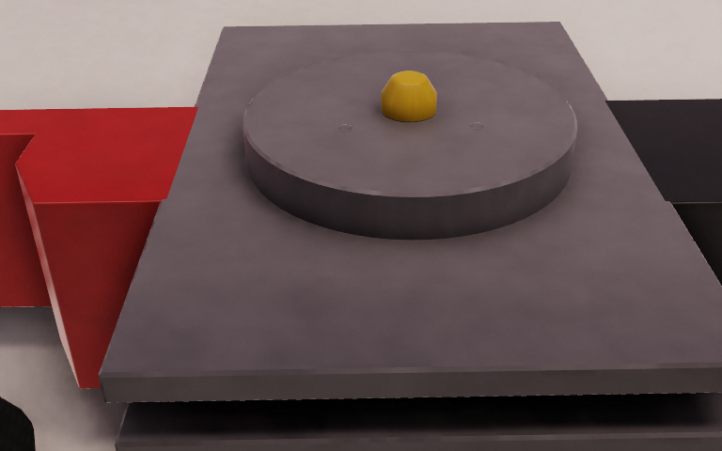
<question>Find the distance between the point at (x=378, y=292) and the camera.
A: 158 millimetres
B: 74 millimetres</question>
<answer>B: 74 millimetres</answer>
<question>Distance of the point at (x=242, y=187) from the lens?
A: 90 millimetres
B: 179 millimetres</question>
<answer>A: 90 millimetres</answer>
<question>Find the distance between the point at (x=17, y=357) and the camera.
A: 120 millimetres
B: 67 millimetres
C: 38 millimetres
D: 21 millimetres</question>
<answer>A: 120 millimetres</answer>
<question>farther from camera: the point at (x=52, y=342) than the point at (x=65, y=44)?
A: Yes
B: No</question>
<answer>B: No</answer>
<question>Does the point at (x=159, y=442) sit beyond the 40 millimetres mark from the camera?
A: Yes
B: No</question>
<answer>A: Yes</answer>
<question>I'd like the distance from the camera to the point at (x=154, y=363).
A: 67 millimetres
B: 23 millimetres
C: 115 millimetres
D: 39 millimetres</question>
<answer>A: 67 millimetres</answer>
